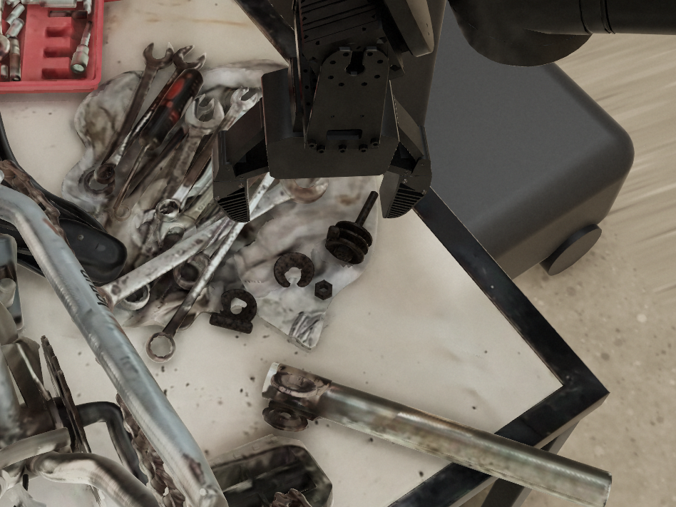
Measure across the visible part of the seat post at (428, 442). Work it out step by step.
Actual span ≈ 24.6 cm
Edge pixels: (262, 390), (607, 499)
Span in pixels = √((607 - 262)² + (499 - 390)²) = 362 px
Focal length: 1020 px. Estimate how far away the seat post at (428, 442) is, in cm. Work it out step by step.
Depth = focal length · actual span / span in pixels = 1020 · 24.6 / 362 = 69.3 cm
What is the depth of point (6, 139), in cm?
83.4
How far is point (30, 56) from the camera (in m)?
0.901
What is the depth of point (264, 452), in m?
0.701
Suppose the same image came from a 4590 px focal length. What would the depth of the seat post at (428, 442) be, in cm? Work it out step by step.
Depth = focal length · actual span / span in pixels = 4590 · 24.6 / 362 = 311.9 cm
